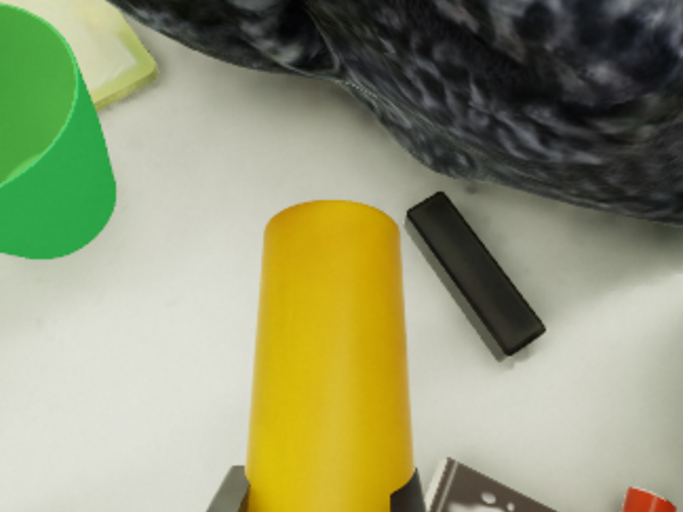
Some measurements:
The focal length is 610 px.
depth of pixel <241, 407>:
0.236 m
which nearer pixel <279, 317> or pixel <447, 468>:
pixel <279, 317>
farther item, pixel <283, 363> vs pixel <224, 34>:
pixel <224, 34>
